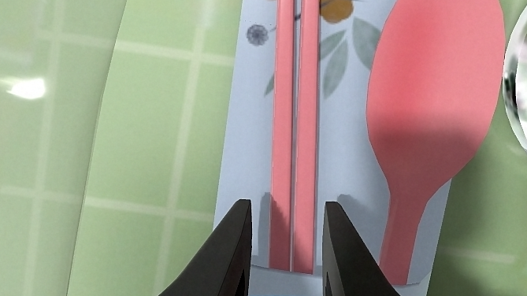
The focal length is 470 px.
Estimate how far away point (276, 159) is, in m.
0.120
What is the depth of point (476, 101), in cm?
11.8
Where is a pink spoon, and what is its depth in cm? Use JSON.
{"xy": [438, 26], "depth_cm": 11.6}
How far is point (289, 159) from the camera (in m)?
0.121
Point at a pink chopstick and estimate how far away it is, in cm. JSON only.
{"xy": [307, 35], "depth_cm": 11.6}
